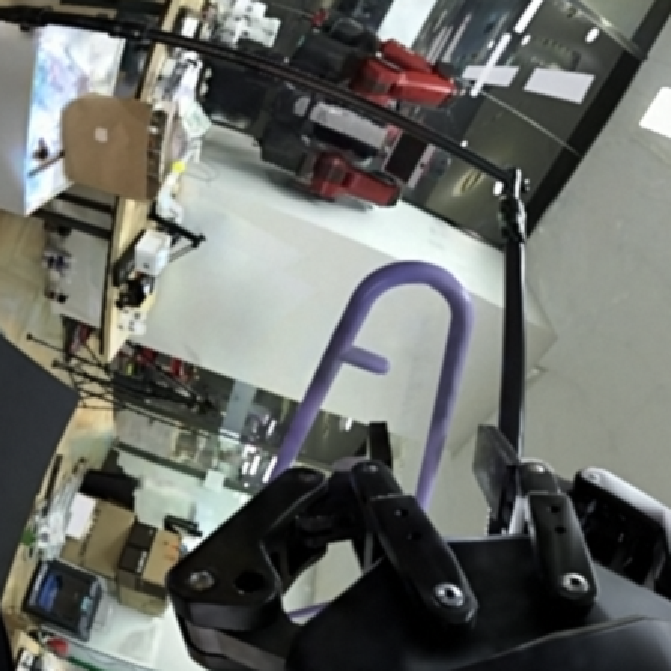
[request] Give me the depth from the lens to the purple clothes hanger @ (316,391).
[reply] I'd say 14.2 cm.
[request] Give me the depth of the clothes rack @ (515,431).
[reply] I'd say 31.0 cm.
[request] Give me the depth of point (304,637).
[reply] I'd say 6.3 cm.
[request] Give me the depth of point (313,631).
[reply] I'd say 6.4 cm.
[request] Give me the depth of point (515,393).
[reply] I'd say 32.8 cm.
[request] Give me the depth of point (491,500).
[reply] I'd say 13.7 cm.
